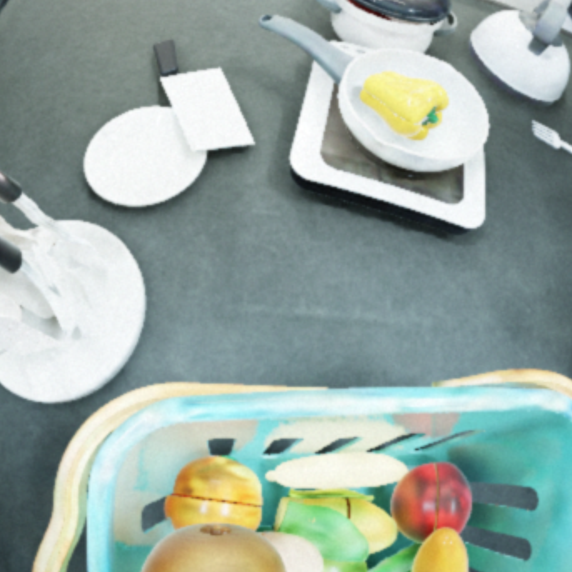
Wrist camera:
Of pixel (167, 489) and the white plate at pixel (134, 139), is the latter farther from the camera? Yep.
Figure out whether pixel (117, 514) or pixel (377, 426) is nearer the camera. Reply in plain English. Of pixel (377, 426) and pixel (117, 514), the one in front from the camera's view is pixel (117, 514).
the depth at pixel (386, 561)? Reply in plain English. From the lens, pixel (386, 561) is about 9.2in away.
Now find how far pixel (167, 489) is from the white plate at pixel (134, 139). Reply in plain English. A string stretched from the white plate at pixel (134, 139) to pixel (167, 489) would measure 10.8in.
distance pixel (89, 110) and pixel (377, 426)
Reply in plain English. The actual distance between pixel (89, 110) and pixel (377, 426) is close to 13.9in.
Say the depth of pixel (507, 342). Reply in plain English. In this image, the depth of pixel (507, 342) is roughly 12.0in.
